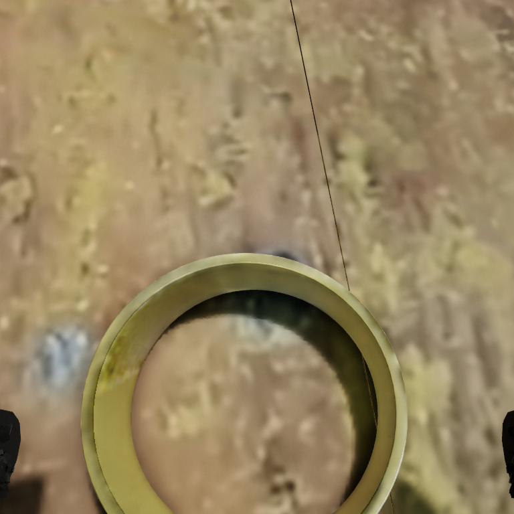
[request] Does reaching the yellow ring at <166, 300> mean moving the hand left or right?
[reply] Left.
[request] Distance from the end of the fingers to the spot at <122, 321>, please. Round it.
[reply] 3 cm.
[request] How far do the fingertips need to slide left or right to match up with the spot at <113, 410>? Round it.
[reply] Left: 3 cm.
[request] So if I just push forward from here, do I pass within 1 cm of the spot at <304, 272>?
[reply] No.
